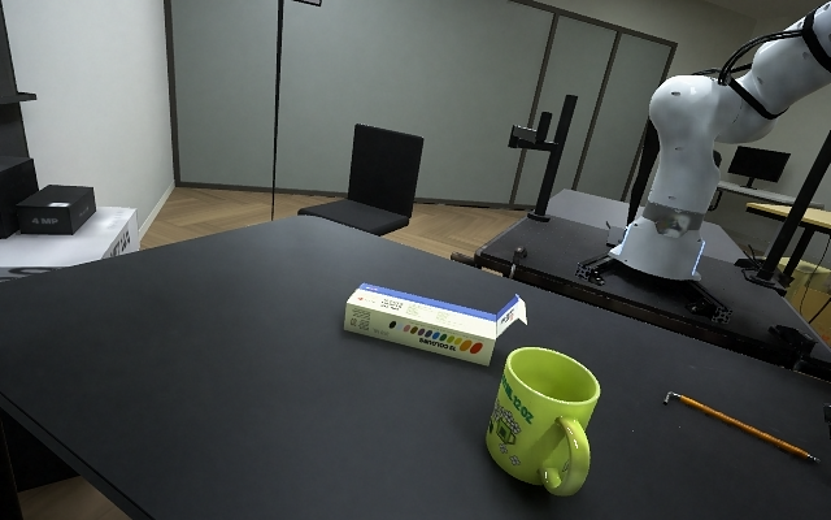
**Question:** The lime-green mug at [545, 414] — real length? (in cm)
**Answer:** 12.4 centimetres

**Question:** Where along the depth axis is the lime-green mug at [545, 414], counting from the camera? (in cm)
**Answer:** 35.4 centimetres

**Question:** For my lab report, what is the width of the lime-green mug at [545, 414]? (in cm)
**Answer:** 8.6 centimetres

